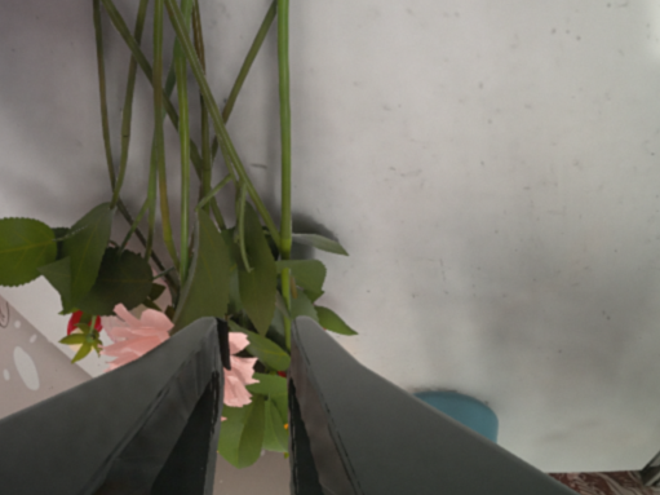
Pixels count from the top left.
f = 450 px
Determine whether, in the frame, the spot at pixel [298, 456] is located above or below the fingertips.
In the frame, the spot at pixel [298, 456] is below the fingertips.
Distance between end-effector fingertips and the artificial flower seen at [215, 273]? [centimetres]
That's about 7.7 centimetres.
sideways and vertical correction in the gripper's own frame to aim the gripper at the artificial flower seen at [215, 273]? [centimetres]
It's 1.8 centimetres to the left and 2.2 centimetres down in the gripper's frame.
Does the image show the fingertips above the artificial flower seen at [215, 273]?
No.
